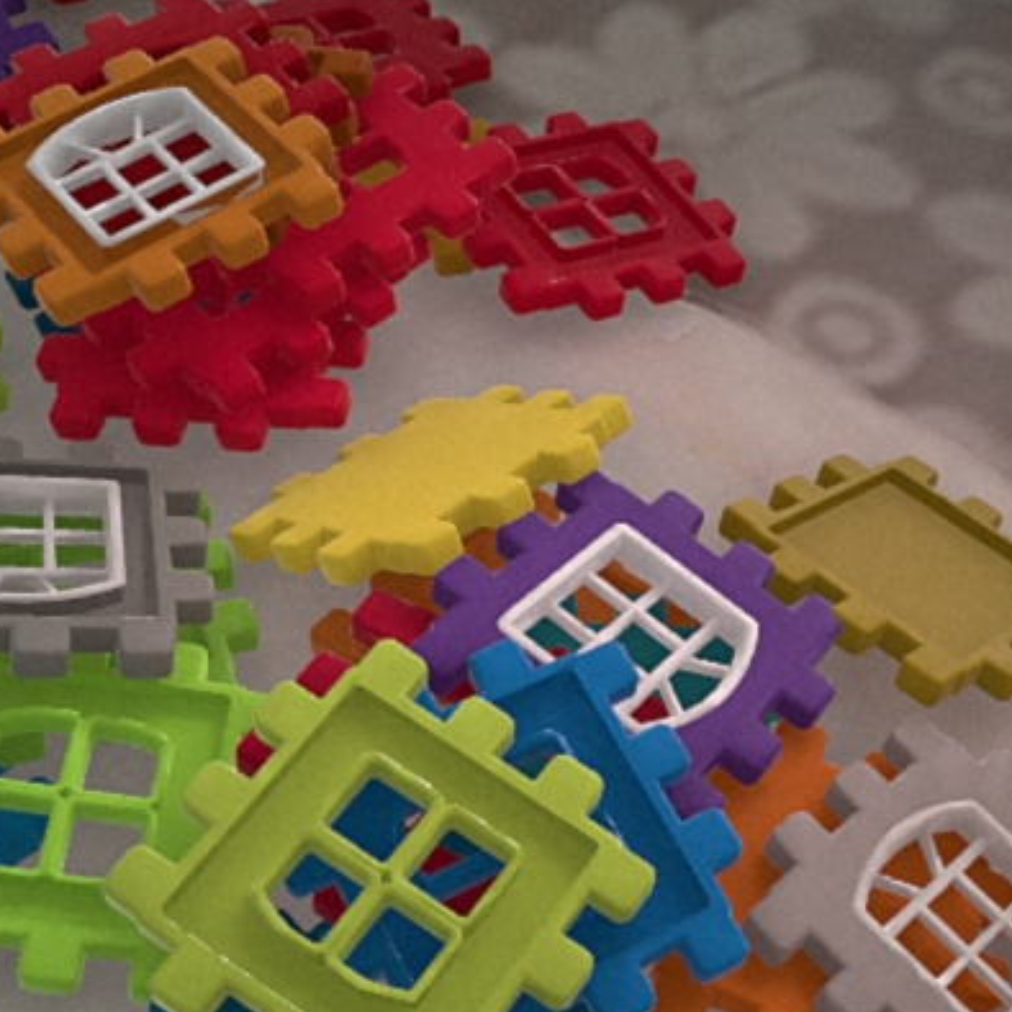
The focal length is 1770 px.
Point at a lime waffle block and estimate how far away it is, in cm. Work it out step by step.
Location: (294, 812)
Edge pixels: (204, 765), (521, 993)
Apparent size = √((521 - 204)² + (993 - 765)²) = 390 px
Real size ≈ 5.0 cm
Distance = focal length × real size / apparent size = 1770 × 5.0 / 390 = 22.7 cm
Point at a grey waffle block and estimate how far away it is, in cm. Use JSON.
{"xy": [789, 910], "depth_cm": 24.3}
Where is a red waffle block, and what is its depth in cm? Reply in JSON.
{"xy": [645, 181], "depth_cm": 36.3}
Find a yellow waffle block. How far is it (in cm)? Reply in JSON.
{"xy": [895, 550], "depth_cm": 29.9}
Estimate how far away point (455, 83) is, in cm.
37.2
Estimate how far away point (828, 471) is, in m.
0.309
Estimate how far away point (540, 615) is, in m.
0.264
